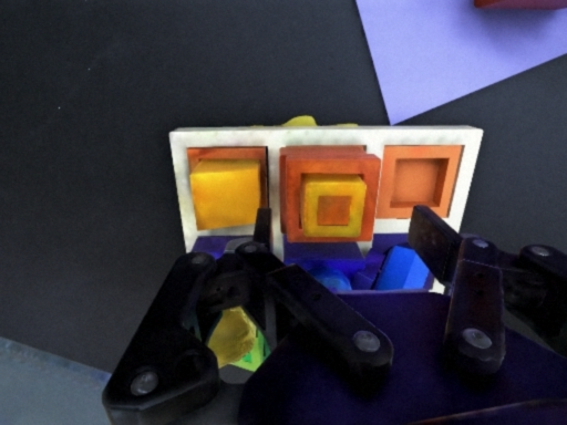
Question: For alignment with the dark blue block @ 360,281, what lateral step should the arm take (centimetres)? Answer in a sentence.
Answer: Relative to the jaws, the side-to-side position of the dark blue block @ 360,281 is 2.2 cm to the right.

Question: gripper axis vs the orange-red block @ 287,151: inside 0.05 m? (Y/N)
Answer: Y

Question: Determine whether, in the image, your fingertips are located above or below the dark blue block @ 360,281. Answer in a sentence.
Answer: In the image, the fingertips are above the dark blue block @ 360,281.

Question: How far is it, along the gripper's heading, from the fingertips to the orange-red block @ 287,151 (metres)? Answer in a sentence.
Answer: Counting only the direction the gripper points, the orange-red block @ 287,151 is ahead of the jaw tips by 0.045 m.

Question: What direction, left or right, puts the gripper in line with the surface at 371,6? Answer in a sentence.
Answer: In the photo, the surface at 371,6 is found to the right of the gripper.

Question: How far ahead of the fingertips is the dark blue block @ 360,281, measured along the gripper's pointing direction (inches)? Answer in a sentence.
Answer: The fingertips would draw even with the dark blue block @ 360,281 after a forward move of 0.6 in.

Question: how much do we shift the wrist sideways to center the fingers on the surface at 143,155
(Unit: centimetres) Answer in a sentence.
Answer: Laterally, the surface at 143,155 lies away from the gripper tips by 13.1 cm to the left.

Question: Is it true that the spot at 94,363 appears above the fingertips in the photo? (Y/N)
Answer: N.

